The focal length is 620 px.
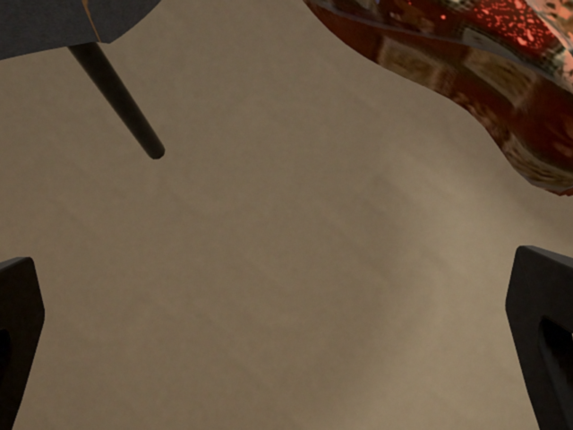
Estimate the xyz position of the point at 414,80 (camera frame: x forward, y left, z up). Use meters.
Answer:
(0.751, -0.155, 0.163)

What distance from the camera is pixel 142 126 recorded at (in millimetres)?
703

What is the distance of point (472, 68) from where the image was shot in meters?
0.674

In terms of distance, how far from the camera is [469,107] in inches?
28.92

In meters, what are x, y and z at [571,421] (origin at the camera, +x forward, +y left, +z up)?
(0.095, -0.043, -0.031)

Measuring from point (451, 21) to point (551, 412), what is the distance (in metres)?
0.589

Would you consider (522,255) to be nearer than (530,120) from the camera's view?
Yes

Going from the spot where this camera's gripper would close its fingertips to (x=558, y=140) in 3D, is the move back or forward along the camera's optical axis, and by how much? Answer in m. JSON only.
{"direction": "forward", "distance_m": 0.515}

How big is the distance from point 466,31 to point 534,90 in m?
0.089

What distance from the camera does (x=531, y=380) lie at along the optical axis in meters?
0.107

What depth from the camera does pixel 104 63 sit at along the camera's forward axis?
1.848ft

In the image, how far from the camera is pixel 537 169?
0.692m

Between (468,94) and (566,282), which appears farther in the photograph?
(468,94)

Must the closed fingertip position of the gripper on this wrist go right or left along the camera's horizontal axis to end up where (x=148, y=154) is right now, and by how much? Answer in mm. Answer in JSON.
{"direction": "left", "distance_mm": 174}

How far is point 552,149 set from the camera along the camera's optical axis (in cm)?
64.9

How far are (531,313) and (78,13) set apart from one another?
0.230 meters

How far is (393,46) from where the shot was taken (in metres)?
0.714

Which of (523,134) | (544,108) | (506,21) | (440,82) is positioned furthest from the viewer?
(440,82)

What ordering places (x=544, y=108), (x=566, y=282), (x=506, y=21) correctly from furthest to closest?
(x=544, y=108) → (x=506, y=21) → (x=566, y=282)

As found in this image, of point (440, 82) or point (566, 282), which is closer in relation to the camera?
point (566, 282)

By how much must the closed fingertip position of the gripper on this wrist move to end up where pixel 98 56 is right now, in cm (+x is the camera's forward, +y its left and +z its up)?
(43.1, 16.4, 15.2)

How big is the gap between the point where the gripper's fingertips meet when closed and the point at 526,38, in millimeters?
547

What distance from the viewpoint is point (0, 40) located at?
0.271 metres

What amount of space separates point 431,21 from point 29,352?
2.001 feet

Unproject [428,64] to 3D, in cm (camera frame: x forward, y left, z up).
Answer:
(71.0, -16.2, 17.2)

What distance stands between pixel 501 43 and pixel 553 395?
57.5 centimetres

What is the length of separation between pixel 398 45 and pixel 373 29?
0.034m
